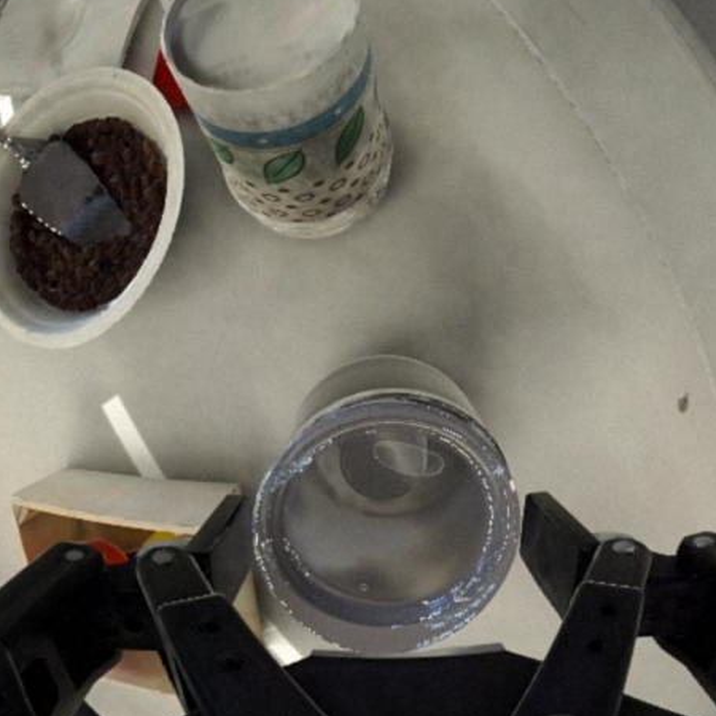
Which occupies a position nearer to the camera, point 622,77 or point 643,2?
point 643,2

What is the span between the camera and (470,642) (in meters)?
0.27

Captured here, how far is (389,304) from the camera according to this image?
0.807 feet

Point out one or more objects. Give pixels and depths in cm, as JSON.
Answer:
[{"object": "white bowl", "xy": [137, 105], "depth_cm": 19.4}, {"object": "steel cake server", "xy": [70, 202], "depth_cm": 21.5}]

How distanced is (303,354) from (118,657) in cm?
19.0

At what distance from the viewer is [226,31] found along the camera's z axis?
102 mm

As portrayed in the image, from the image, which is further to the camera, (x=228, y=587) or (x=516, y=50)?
(x=516, y=50)

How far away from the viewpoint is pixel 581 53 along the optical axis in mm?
194

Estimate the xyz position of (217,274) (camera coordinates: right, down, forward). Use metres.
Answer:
(-0.081, -0.047, 0.247)

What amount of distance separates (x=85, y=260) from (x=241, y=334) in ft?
0.34

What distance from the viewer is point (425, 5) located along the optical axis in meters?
0.23

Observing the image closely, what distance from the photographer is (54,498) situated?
20.7 cm

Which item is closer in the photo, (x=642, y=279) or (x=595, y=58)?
(x=595, y=58)

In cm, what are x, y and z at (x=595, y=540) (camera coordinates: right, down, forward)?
(5.3, 4.2, 8.7)

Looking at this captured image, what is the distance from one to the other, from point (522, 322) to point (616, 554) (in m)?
0.18

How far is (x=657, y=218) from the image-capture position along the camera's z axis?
0.23 meters

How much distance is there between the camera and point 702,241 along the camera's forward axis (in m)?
0.20

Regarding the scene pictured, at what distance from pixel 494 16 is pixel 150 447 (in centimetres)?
35.8
